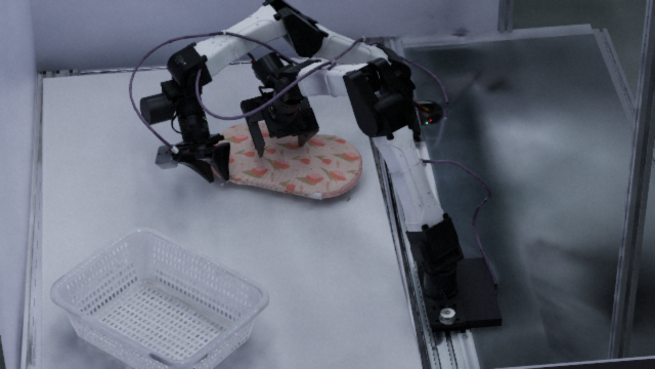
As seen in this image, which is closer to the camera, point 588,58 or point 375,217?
point 375,217

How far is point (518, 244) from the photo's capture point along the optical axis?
369.8 cm

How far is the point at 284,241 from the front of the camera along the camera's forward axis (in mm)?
3717

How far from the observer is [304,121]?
12.467 ft

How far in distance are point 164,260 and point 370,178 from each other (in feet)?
1.737

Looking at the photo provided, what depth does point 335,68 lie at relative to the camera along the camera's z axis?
3518 mm

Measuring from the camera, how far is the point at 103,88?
414.9cm

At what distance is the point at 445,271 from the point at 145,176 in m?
0.738

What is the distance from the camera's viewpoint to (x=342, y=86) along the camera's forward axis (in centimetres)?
348.7

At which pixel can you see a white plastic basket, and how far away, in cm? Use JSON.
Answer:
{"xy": [92, 322], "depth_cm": 336.8}

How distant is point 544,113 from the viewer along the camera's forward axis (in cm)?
405.1

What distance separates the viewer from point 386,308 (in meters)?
3.555

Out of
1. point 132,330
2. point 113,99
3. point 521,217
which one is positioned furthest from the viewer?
point 113,99

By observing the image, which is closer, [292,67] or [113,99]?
[292,67]

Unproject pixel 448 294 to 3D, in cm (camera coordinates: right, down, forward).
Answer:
(23.0, 20.9, 353.1)

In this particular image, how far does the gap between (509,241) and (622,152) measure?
393 millimetres

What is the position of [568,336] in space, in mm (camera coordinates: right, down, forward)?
(452, 285, 3481)

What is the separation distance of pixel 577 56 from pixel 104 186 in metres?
1.131
